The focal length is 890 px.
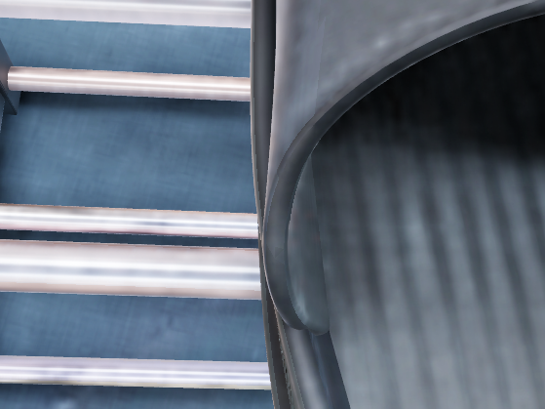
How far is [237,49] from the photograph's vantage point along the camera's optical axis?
395 millimetres

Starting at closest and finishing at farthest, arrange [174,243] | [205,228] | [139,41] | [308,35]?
[308,35] < [205,228] < [174,243] < [139,41]

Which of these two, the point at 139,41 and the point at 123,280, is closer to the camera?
the point at 123,280

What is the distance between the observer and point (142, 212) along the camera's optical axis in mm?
339

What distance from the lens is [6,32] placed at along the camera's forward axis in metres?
0.39

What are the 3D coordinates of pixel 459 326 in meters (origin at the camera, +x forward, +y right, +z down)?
(0.151, 0.032, 0.021)

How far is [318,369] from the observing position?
135 millimetres

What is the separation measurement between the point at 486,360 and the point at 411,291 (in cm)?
1.7

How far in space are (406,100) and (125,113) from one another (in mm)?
237

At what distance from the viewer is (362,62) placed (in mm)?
113

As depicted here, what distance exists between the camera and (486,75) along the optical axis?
16.8 centimetres

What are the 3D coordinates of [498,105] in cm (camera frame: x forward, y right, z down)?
(16.6, 4.3, -1.9)

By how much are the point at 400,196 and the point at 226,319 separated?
0.21 metres

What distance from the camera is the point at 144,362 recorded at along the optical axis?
322mm

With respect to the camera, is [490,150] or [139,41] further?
[139,41]

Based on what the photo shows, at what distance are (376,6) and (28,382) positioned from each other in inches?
9.68

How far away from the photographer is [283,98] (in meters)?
0.12

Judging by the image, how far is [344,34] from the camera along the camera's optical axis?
116mm

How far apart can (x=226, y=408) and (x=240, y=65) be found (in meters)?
0.15

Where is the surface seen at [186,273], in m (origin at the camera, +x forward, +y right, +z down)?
(0.166, -0.016, 0.013)

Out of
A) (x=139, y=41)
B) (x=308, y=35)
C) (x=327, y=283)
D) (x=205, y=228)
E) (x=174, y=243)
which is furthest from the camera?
(x=139, y=41)

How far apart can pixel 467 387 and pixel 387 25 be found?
2.60 inches
